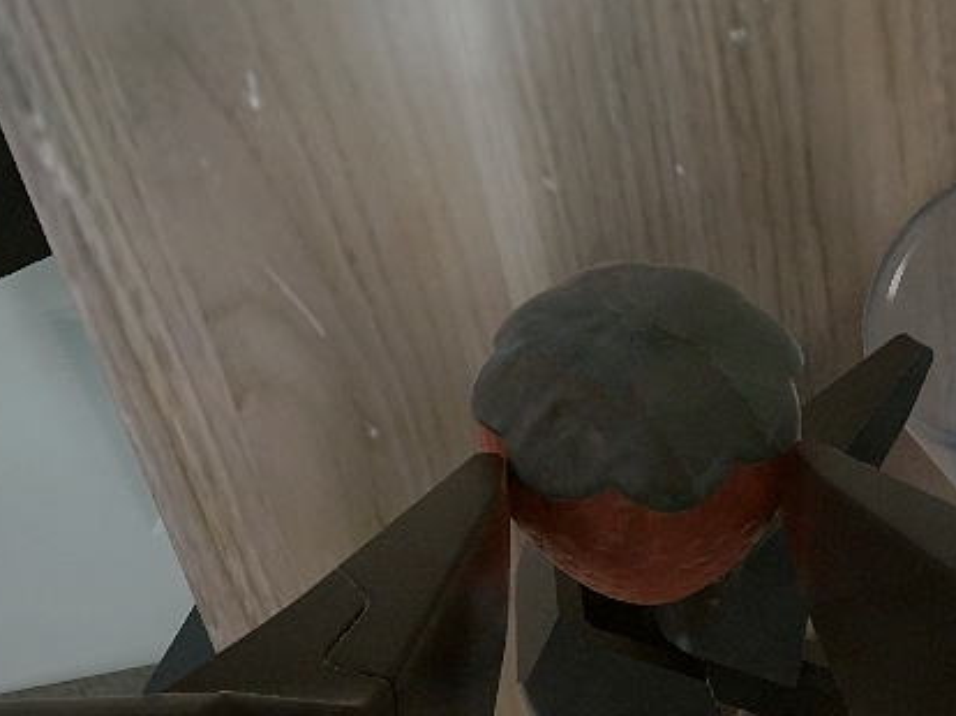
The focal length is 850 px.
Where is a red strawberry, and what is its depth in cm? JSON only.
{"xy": [673, 483], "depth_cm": 9.4}
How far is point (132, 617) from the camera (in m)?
0.835
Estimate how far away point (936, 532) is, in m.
0.076
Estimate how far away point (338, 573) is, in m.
0.073
